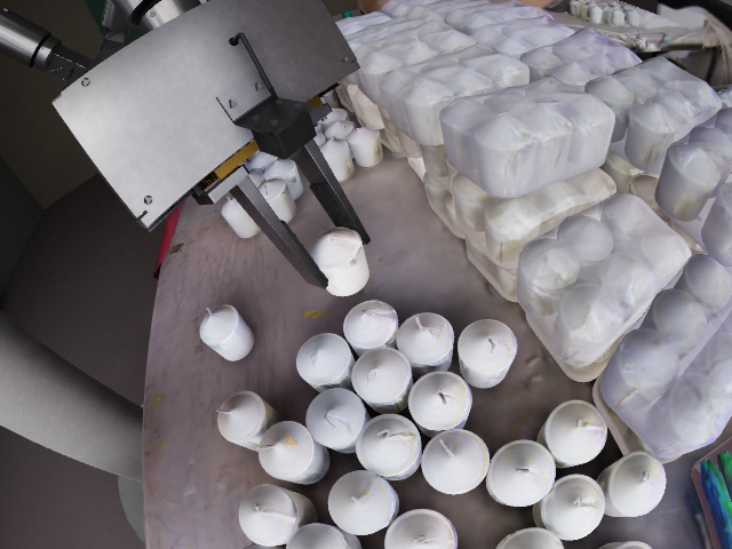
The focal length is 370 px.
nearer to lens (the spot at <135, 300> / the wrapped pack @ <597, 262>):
the wrapped pack @ <597, 262>
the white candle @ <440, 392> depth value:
19.4 cm
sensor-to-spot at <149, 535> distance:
20.9 cm
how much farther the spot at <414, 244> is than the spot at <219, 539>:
12.9 cm
